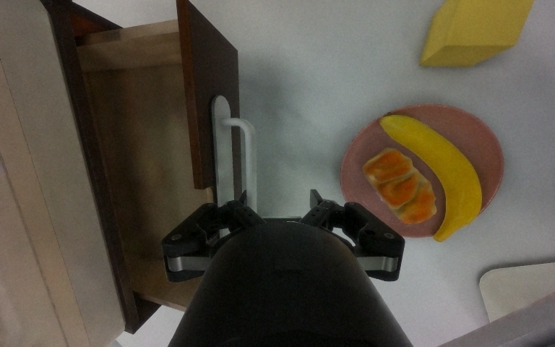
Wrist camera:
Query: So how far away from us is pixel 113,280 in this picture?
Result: 7.6 in
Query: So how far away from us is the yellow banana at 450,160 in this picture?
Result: 8.9 in
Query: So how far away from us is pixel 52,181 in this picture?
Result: 5.6 in
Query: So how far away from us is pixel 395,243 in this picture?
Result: 3.8 in
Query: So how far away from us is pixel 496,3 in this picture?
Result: 6.7 in
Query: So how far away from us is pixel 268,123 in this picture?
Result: 12.6 in
